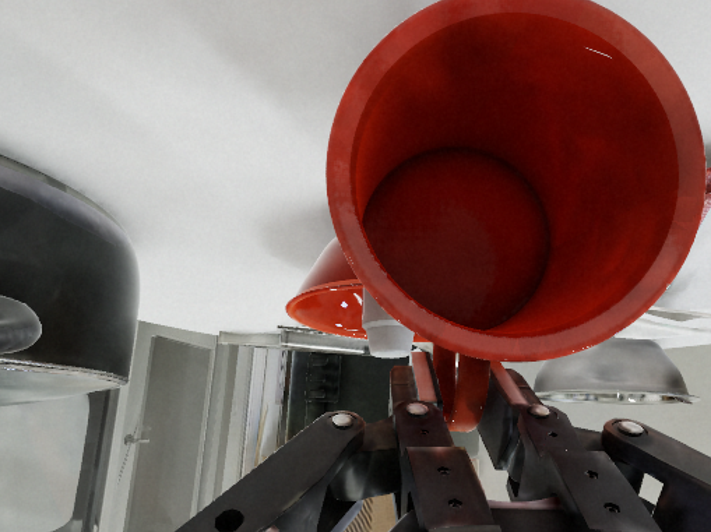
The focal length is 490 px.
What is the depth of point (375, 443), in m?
0.117
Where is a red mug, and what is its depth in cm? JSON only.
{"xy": [479, 215], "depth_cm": 19.6}
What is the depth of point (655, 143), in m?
0.124
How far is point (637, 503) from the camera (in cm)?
8.5
